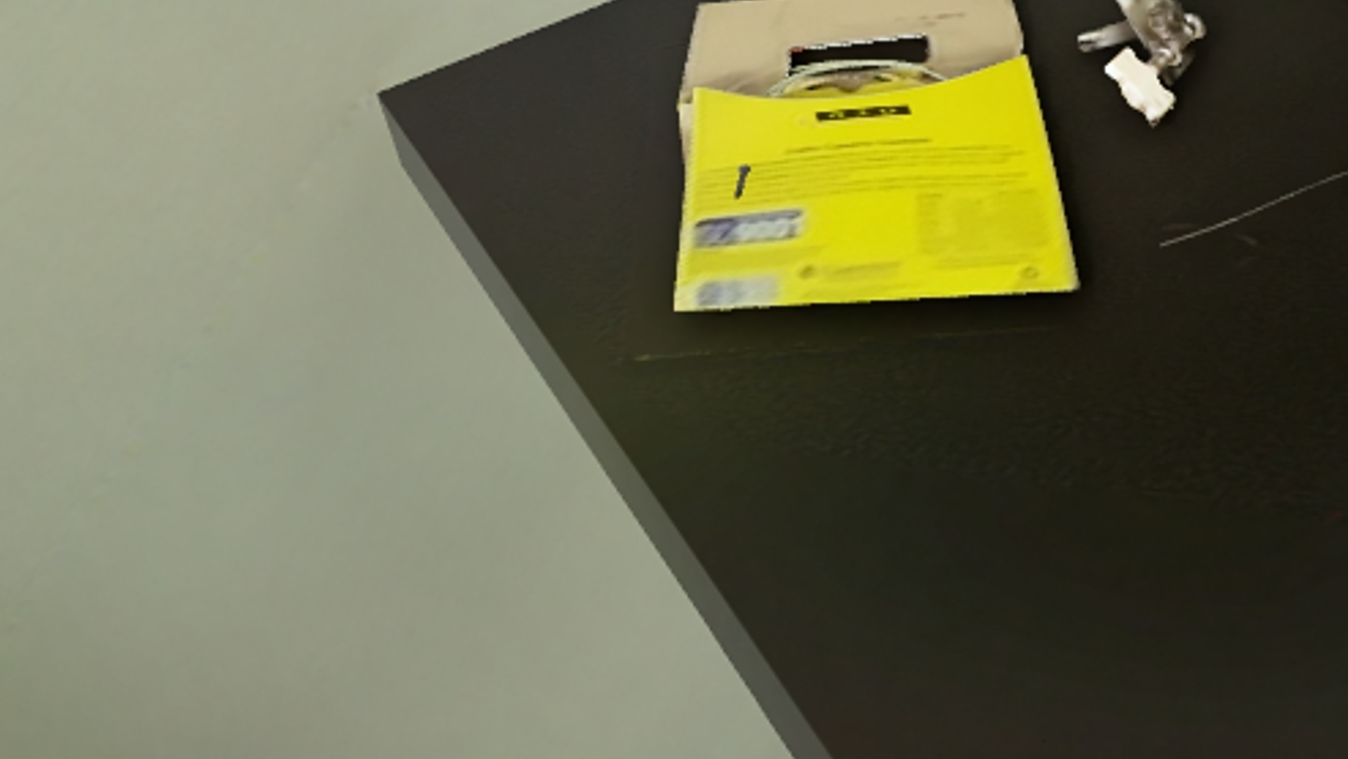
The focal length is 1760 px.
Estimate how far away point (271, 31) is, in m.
0.581
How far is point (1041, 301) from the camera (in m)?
0.458
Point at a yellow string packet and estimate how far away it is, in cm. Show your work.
Pixel: (945, 135)
Edges: (682, 131), (1042, 111)
Size in the image = √((1042 - 682)² + (131 - 111)²) = 361 px
Actual size ≈ 10.7 cm
Distance from the camera = focal length × actual size / size in the image = 1760 × 10.7 / 361 = 52.2 cm
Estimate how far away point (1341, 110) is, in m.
0.504
